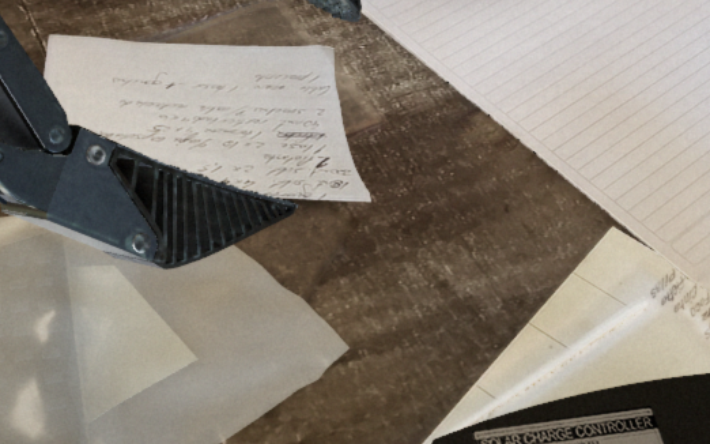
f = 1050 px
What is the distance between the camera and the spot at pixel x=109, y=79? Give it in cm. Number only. 50.5
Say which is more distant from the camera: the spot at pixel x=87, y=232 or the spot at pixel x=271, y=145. spot at pixel x=271, y=145
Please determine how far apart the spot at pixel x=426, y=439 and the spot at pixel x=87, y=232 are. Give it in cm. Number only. 19.2
